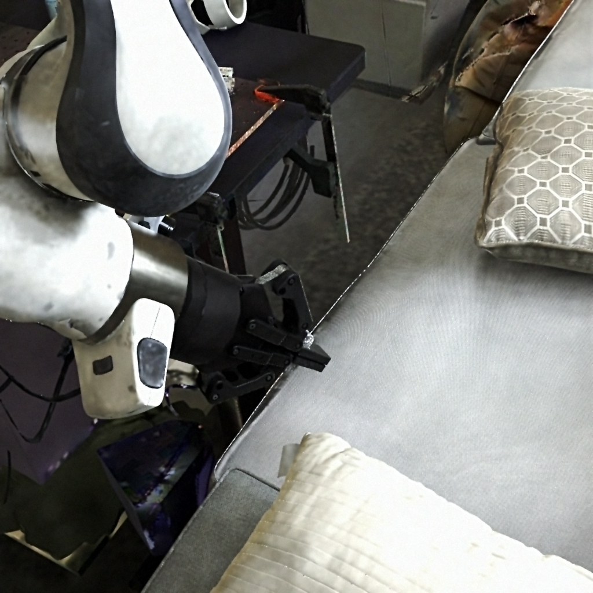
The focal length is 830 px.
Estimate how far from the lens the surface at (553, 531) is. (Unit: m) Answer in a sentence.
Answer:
Seen from the camera, the surface at (553, 531) lies at a depth of 0.980 m.
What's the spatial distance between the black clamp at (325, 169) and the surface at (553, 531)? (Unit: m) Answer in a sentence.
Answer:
The surface at (553, 531) lies at a distance from the black clamp at (325, 169) of about 0.529 m.
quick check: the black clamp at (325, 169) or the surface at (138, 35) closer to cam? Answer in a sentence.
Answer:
When the black clamp at (325, 169) and the surface at (138, 35) are compared by distance to the camera, the closer is the surface at (138, 35).
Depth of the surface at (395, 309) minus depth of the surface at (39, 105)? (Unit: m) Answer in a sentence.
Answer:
The depth of the surface at (395, 309) exceeds that of the surface at (39, 105) by 0.796 m.
